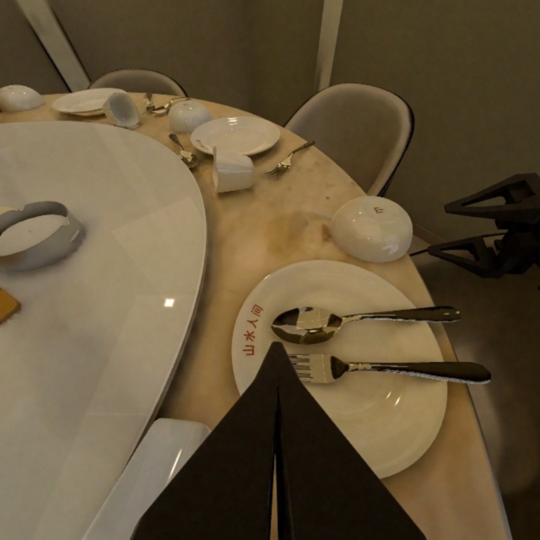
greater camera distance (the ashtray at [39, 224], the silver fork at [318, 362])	The ashtray
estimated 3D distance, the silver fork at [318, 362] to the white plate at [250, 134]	53.3 centimetres
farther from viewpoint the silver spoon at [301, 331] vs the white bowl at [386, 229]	The white bowl
